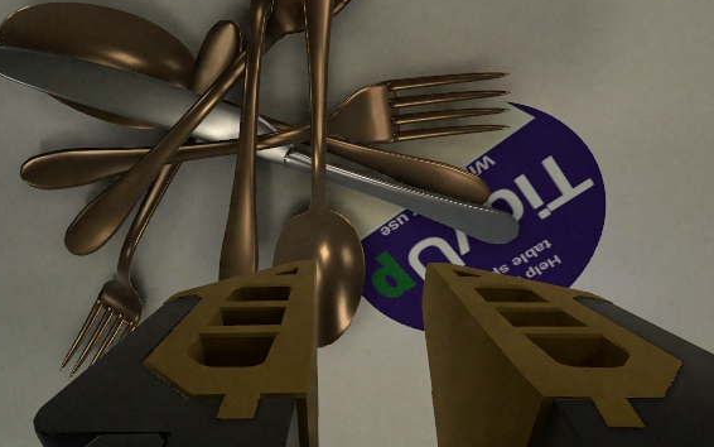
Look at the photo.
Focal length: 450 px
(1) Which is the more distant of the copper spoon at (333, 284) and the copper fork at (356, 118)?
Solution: The copper spoon
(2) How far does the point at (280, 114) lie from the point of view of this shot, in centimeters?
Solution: 19.1 centimeters
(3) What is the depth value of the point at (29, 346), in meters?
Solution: 0.248 meters
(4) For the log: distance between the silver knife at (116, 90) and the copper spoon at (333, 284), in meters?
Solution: 0.127 meters
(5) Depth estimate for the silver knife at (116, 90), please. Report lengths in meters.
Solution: 0.165 meters
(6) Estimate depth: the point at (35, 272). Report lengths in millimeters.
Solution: 225 millimeters
